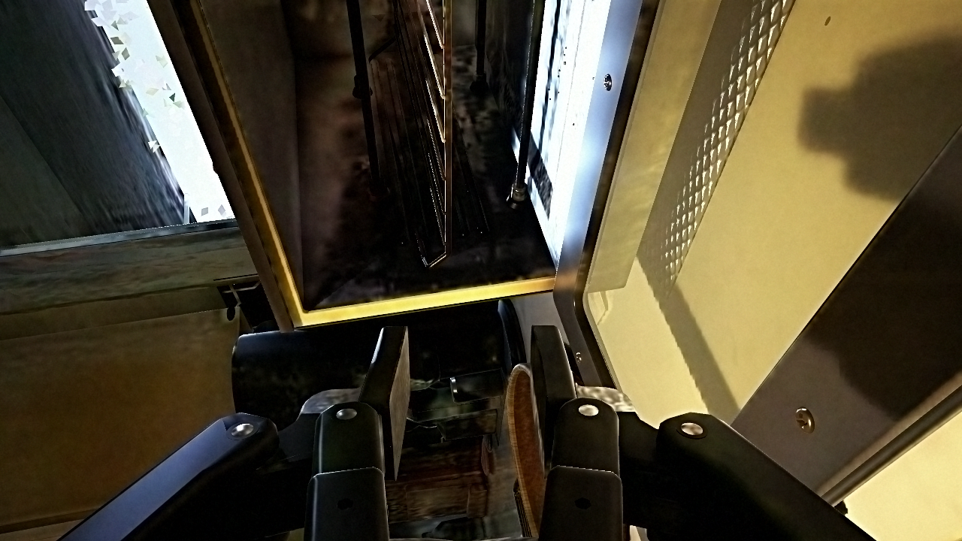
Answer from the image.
| point (407, 223) side-to-side offset relative to the gripper | left: 4.8 centimeters |
| finger-to-point (244, 185) gap | 18.5 centimeters |
| sideways offset of point (348, 233) from fingertips | left: 8.8 centimeters |
| forward end effector travel left to point (348, 233) | 26.1 centimeters |
